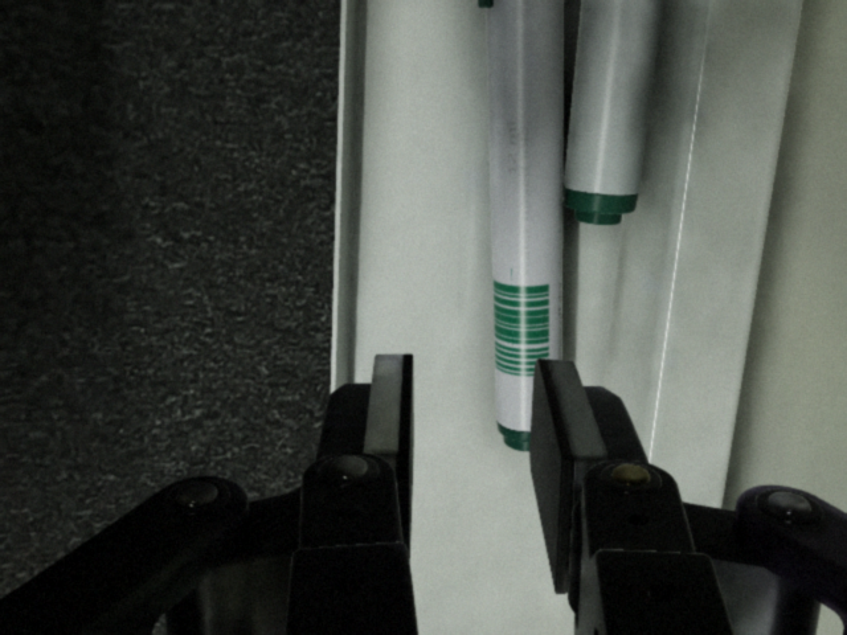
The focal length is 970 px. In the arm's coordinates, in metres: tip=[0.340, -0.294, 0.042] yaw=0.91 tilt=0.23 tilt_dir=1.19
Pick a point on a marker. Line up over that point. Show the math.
Marker: pixel (524, 28)
Spot straight below the gripper: (391, 293)
Offset right in the picture ≈ 0.028 m
Offset up in the picture ≈ 0.062 m
Picture right, in the arm's axes = (cos(yaw), sin(yaw)) = (cos(0.91), sin(0.91)) = (0.614, 0.790)
Picture up, in the arm's axes = (-sin(yaw), cos(yaw)) = (-0.790, 0.614)
Move = offset right * picture right + offset up * picture up = 0.028 * (0.614, 0.790) + 0.062 * (-0.790, 0.614) = (-0.032, 0.060) m
New position = tip + move = (0.340, -0.294) + (-0.032, 0.060) = (0.308, -0.234) m
Length of the move = sqrt((-0.032)^2 + 0.060^2) = 0.068 m
Lined up before moving (within 0.02 m)? 0.068 >= 0.02, so no
